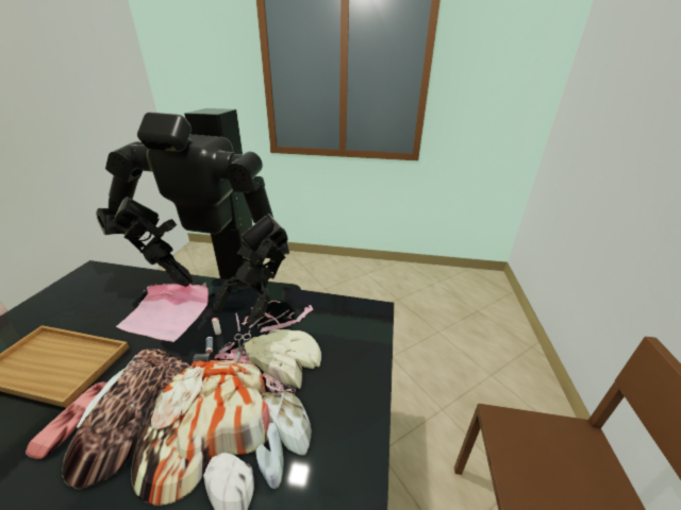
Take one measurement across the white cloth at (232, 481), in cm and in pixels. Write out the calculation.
Actual span ≈ 10.9 cm
Endpoints: (204, 481), (254, 481)
Apparent span = 254 − 204 = 50 px
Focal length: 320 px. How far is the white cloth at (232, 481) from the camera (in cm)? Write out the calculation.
Depth = focal length × actual span ÷ apparent span = 320 × 10.9 ÷ 50 = 69.8 cm
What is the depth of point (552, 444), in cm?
104.2
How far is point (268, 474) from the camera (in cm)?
71.9
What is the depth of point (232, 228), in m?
1.449
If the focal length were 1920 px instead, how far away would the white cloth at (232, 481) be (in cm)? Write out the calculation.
Depth = focal length × actual span ÷ apparent span = 1920 × 10.9 ÷ 50 = 418.6 cm
